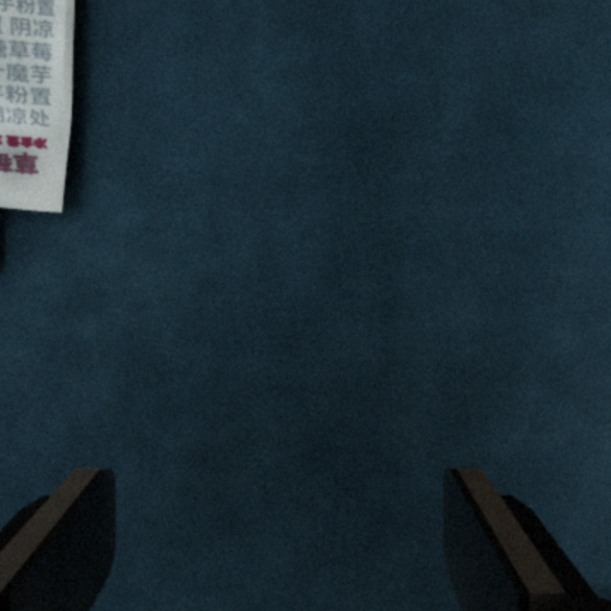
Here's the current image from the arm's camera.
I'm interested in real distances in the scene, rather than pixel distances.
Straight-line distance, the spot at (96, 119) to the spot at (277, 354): 0.120 m.
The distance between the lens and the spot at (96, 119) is 0.197 m.
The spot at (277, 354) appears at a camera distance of 0.215 m.
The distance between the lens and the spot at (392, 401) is 0.218 m.
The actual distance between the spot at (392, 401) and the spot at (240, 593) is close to 0.101 m.
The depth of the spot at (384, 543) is 0.230 m.
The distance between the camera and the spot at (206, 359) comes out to 0.216 m.
